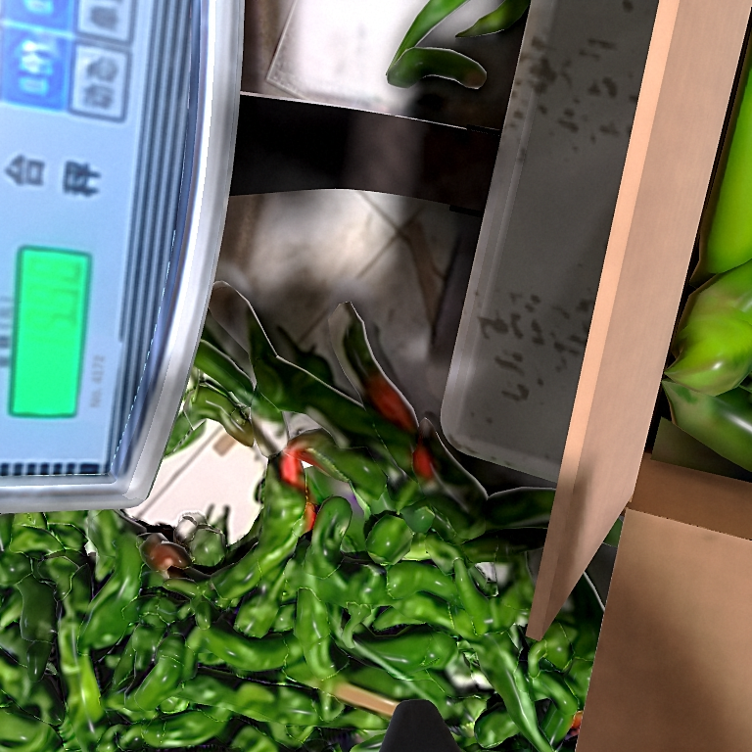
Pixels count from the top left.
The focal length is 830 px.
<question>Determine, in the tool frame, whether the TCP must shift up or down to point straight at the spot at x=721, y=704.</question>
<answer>down</answer>
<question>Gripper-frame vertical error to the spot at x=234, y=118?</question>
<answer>up by 6.5 cm</answer>
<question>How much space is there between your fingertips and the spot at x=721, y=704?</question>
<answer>roughly 11.0 cm</answer>
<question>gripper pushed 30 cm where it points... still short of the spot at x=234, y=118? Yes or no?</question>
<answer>no</answer>
